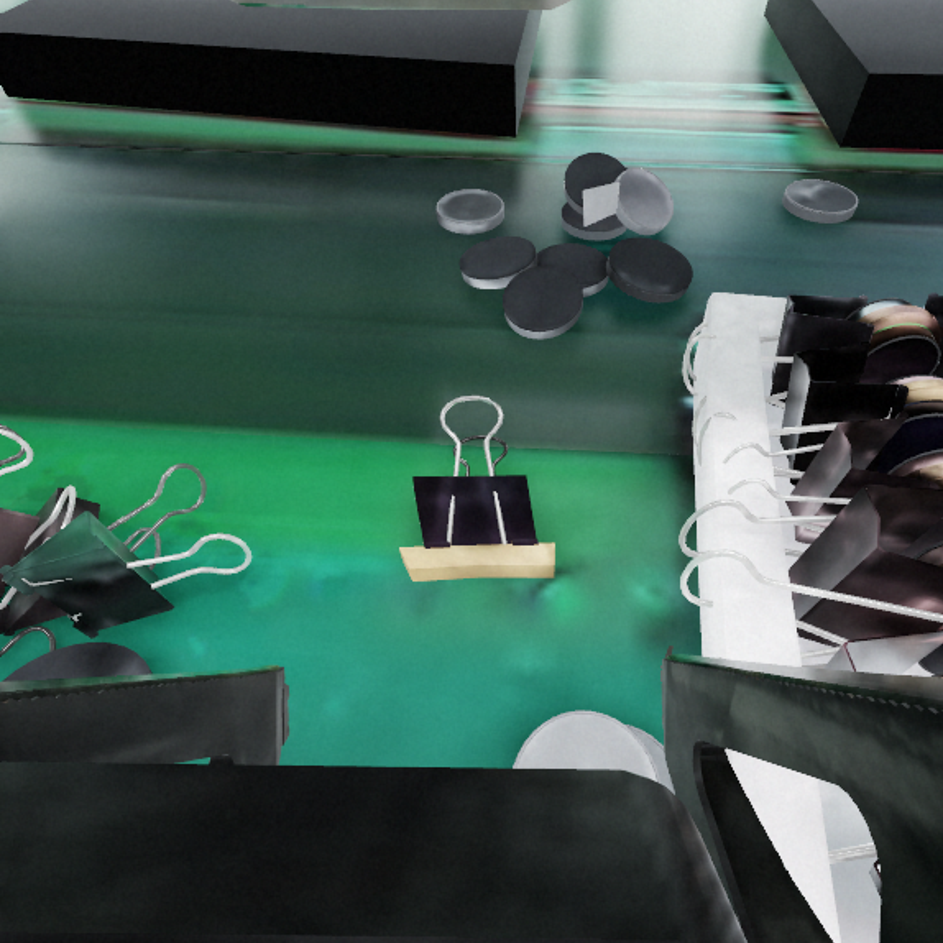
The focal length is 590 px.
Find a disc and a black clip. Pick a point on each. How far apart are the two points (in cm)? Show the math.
Disc: at (549, 308), depth ≈ 28.0 cm
Black clip: at (465, 529), depth ≈ 20.3 cm
Difference across the image ≈ 10.1 cm
Depth difference = 28.0 - 20.3 = 7.7 cm
Distance = √(difference across the image² + depth difference²) = √(10.1² + 7.7²) = 12.7 cm
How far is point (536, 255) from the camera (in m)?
0.304
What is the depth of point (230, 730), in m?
0.079
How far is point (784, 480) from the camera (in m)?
0.209
